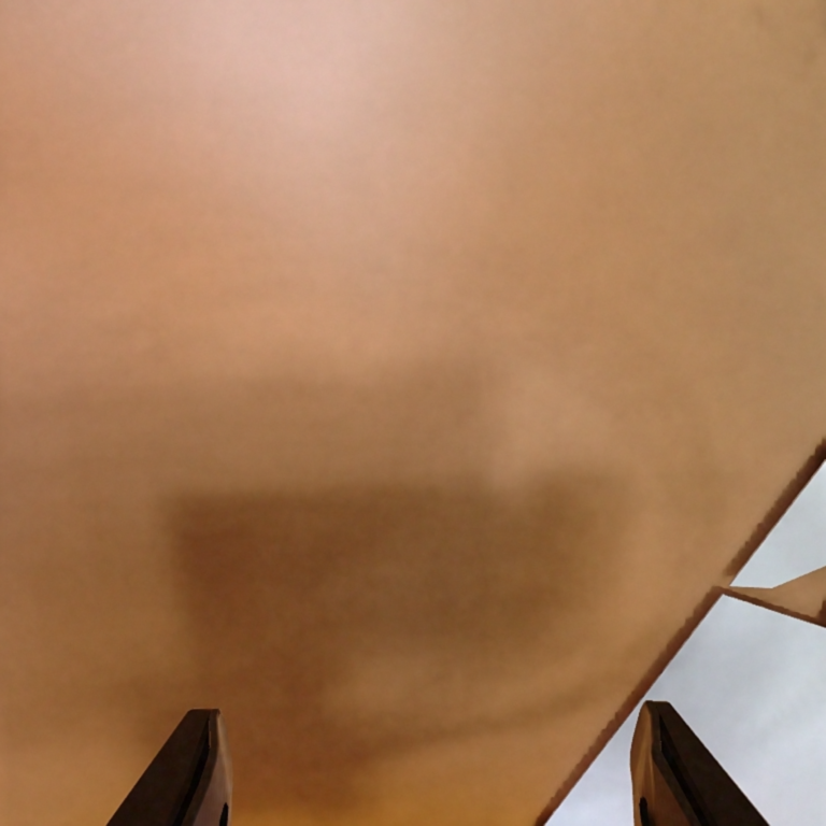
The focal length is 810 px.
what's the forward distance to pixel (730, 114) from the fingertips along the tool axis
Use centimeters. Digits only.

10.0

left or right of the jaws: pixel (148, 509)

left

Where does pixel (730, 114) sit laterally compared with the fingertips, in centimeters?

right 6.1

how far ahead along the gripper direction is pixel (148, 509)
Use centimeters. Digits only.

6.9

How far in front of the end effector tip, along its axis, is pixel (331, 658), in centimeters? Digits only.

7.0

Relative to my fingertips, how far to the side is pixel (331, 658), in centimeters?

left 2.4

